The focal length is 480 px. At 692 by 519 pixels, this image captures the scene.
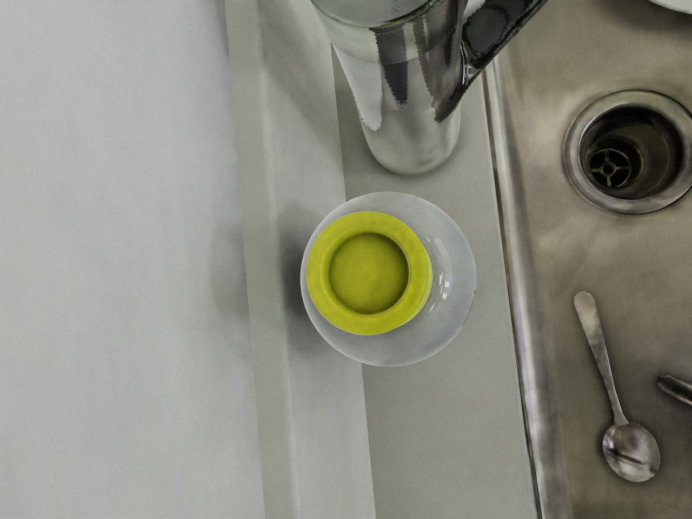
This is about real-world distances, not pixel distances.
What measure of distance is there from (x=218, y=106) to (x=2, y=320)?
11.2cm

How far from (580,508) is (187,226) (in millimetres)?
426

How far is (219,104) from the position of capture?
0.168 metres

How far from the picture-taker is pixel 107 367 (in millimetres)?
98

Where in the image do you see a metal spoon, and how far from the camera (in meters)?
(631, 449), 0.405 meters

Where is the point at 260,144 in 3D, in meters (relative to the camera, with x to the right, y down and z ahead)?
(-0.031, -0.042, 0.177)

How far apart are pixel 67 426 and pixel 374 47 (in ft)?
0.444

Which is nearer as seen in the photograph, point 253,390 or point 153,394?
point 153,394

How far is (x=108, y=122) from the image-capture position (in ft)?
0.352

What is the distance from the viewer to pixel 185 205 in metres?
0.137

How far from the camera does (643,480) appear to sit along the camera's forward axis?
15.29 inches

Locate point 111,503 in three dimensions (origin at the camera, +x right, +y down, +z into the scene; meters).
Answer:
(-0.046, 0.048, 0.095)

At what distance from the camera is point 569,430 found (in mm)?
417

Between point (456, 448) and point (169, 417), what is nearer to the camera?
point (169, 417)

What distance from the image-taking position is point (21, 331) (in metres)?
0.079

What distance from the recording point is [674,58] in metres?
0.428

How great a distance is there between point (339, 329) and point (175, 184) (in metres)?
0.065

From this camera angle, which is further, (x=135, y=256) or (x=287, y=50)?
(x=287, y=50)
